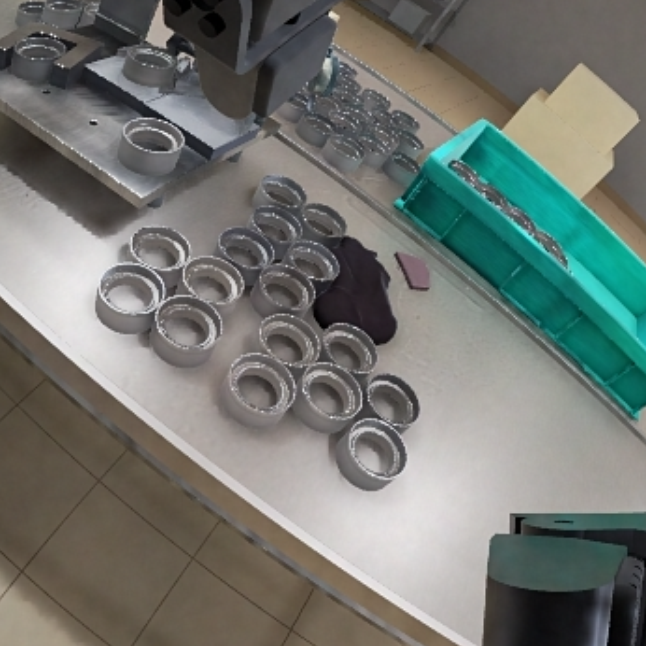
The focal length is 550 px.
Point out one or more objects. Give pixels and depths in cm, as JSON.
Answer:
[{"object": "metal ring", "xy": [42, 71], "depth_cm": 60.0}, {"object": "silver ring", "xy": [174, 307], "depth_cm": 56.5}, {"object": "green plastic crate", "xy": [645, 353], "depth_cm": 82.4}]

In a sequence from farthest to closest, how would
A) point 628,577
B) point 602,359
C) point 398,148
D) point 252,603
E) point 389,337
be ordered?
point 252,603, point 398,148, point 602,359, point 389,337, point 628,577

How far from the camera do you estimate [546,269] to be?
2.782 feet

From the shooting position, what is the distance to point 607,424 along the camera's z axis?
844mm

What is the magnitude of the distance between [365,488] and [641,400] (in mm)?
636

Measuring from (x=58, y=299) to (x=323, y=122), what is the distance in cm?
62.5

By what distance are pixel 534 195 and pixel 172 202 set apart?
82.2 centimetres

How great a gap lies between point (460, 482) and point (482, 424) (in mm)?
110

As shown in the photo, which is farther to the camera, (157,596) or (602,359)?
(157,596)

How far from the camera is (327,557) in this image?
0.467 m

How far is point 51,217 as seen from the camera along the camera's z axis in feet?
1.949

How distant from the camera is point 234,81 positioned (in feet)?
0.317

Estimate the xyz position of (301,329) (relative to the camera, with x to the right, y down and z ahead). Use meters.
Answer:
(-0.024, 0.007, 0.622)

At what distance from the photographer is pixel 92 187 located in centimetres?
65.3

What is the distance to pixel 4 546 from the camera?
99.9 cm

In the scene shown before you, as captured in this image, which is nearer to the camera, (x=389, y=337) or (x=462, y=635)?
(x=462, y=635)

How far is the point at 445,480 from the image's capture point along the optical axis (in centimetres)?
60.3

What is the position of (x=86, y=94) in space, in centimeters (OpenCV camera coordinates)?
(-30.4, -30.0, 62.9)
